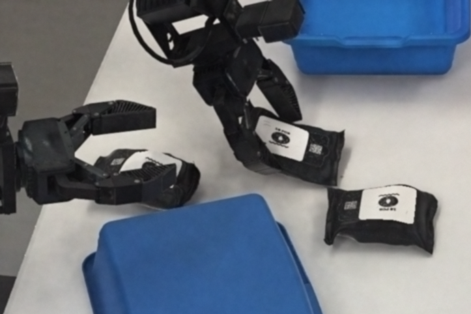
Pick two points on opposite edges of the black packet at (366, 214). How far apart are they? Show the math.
True size ≈ 12.3 cm
Edges: (327, 211), (433, 220)
Apparent size = √((433 − 327)² + (220 − 211)²) = 106 px
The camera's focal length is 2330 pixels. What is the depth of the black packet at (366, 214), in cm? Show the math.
Distance = focal length × true size ÷ apparent size = 2330 × 12.3 ÷ 106 = 270.4 cm
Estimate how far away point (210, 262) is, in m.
2.547
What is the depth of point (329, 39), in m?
2.828
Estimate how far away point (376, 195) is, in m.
2.688
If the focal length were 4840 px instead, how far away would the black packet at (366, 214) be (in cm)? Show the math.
Distance = focal length × true size ÷ apparent size = 4840 × 12.3 ÷ 106 = 561.6 cm
